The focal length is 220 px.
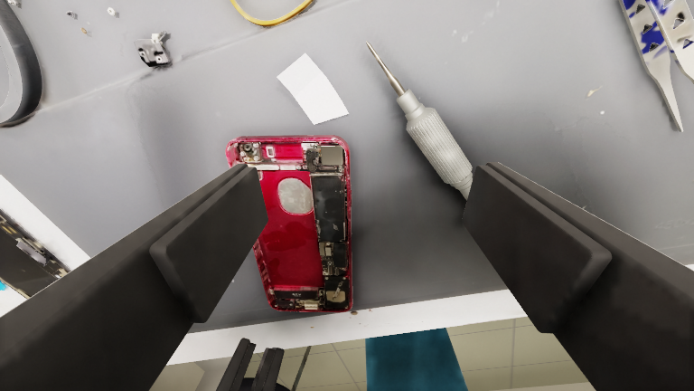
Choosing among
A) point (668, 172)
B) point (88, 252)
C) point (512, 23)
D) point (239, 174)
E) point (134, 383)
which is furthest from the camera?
point (88, 252)

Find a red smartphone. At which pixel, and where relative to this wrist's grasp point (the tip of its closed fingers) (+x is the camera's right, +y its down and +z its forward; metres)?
(295, 274), offset (-0.044, 0.059, 0.086)

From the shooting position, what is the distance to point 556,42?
95 mm

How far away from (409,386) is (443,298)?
231 millimetres

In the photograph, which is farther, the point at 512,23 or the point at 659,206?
the point at 659,206

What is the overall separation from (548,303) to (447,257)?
115 millimetres

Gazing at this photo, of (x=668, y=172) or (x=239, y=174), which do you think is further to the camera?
(x=668, y=172)

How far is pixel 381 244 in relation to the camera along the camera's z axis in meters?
0.151

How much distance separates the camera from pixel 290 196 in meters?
0.133

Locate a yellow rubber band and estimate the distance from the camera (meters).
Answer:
(235,3), 0.092 meters

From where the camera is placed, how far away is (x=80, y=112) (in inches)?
4.60

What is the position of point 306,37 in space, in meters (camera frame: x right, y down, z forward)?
(-0.018, -0.069, 0.097)

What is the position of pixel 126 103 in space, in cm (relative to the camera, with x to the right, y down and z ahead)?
(-11.3, -4.7, 11.4)

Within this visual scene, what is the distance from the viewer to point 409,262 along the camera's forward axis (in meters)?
0.158

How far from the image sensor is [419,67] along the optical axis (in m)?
0.101

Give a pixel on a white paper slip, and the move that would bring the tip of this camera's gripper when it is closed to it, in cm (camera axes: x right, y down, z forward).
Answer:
[322,97], offset (-1.8, -4.7, 2.8)

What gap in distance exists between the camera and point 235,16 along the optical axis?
96 millimetres

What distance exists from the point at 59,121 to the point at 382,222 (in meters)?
0.188

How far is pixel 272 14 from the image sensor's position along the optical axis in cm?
9.6

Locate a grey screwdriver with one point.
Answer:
(430,136)
